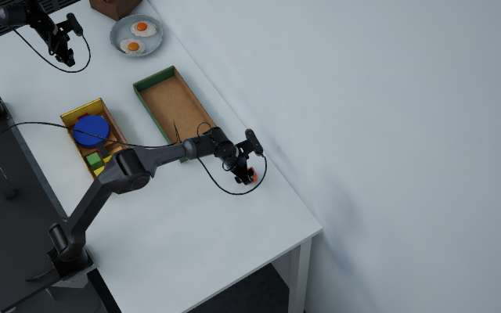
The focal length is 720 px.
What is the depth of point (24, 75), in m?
2.393
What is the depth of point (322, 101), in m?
1.650
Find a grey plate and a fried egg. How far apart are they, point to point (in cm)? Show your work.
Grey plate: at (117, 31), depth ≈ 248.1 cm
Fried egg: at (138, 46), depth ≈ 242.7 cm
Gap across the image ≈ 9.8 cm
Depth gap = 248.1 − 242.7 = 5.4 cm
Total distance = √(gap across the image² + depth gap²) = √(9.8² + 5.4²) = 11.2 cm
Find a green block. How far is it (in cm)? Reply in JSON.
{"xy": [92, 163], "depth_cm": 214.6}
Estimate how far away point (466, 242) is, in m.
1.376
